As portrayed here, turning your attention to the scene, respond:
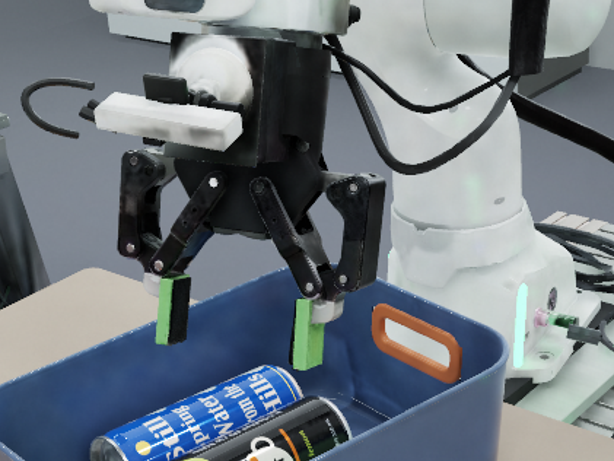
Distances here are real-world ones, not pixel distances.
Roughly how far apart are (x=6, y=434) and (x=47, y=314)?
0.312m

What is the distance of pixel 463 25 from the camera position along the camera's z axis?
1.073m

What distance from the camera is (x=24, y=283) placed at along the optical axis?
7.151 feet

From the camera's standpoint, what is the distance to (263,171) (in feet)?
2.328

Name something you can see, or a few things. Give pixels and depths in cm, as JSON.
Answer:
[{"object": "cable coil", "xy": [546, 226], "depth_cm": 139.5}]

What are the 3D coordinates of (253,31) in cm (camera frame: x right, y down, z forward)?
(-2.7, -9.9, 68.4)

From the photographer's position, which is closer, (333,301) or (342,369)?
(333,301)

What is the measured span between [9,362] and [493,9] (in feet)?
1.505

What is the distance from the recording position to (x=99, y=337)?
1.084 metres

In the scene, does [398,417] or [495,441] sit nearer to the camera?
[398,417]

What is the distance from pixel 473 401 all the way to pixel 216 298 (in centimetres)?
19.9

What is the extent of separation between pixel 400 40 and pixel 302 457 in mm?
415

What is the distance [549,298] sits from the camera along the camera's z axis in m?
1.237

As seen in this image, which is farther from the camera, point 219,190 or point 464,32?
point 464,32

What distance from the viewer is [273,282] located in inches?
36.68

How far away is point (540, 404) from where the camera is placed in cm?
117.6

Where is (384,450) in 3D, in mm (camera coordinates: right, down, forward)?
(42, 120, 752)

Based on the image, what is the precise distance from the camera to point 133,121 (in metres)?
0.625
